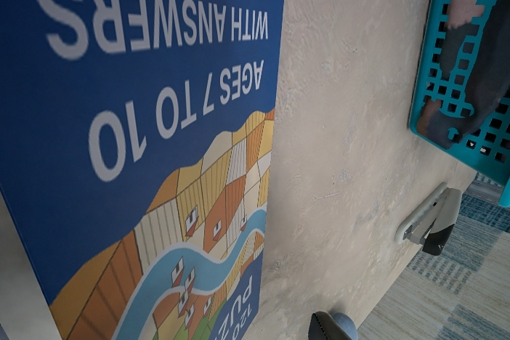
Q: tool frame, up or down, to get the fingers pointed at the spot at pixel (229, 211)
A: You'd move up.
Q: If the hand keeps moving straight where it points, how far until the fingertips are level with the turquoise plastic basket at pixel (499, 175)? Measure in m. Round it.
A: Around 0.16 meters forward.
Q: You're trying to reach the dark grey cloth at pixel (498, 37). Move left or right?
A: Going by the photo, right.
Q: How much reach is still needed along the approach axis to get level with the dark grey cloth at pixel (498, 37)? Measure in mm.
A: I'd say 165 millimeters.
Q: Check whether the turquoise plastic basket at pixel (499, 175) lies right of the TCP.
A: Yep.
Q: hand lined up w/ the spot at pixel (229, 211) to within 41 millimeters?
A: Yep.
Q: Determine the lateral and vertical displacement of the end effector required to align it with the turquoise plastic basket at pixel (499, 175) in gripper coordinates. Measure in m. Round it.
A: It's 0.23 meters right and 0.02 meters down.
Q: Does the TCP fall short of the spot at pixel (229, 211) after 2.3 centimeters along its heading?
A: Yep.
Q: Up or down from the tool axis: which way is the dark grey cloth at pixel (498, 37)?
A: Shift up.
